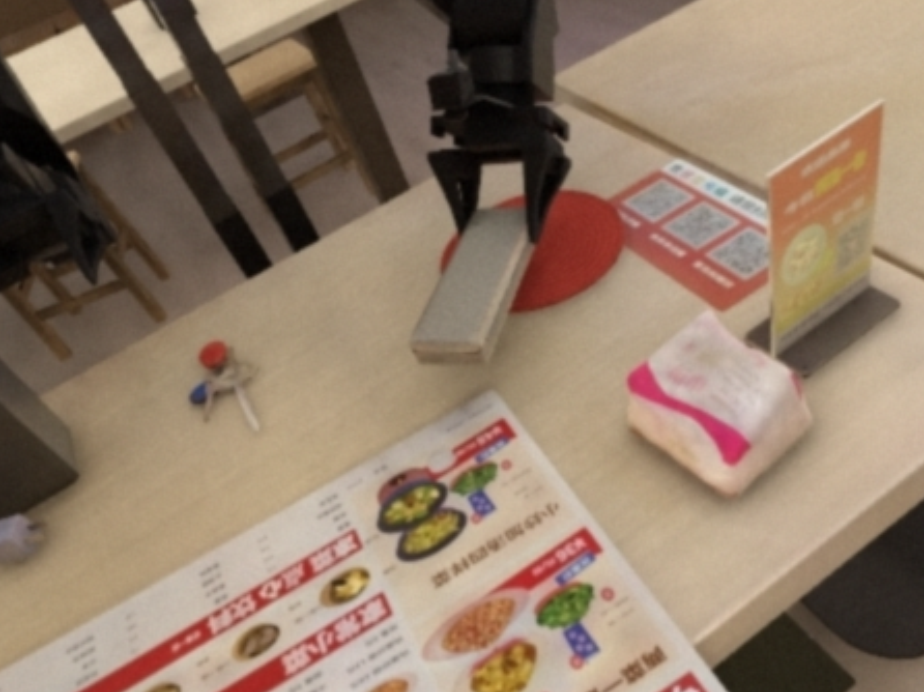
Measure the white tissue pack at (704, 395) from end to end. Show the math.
Actual size ≈ 10.6 cm
Edge pixels: (650, 355), (782, 454)
Size in pixels = sqrt((782 - 650)^2 + (454 - 355)^2) = 165 px
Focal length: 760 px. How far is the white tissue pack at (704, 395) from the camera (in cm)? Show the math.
Distance from the camera = focal length * actual size / size in pixels = 760 * 10.6 / 165 = 48.8 cm
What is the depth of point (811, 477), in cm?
48.0
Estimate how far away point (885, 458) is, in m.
0.476
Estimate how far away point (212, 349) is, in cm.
72.4
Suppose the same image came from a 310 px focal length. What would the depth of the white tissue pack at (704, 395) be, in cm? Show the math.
Distance from the camera = focal length * actual size / size in pixels = 310 * 10.6 / 165 = 19.9 cm
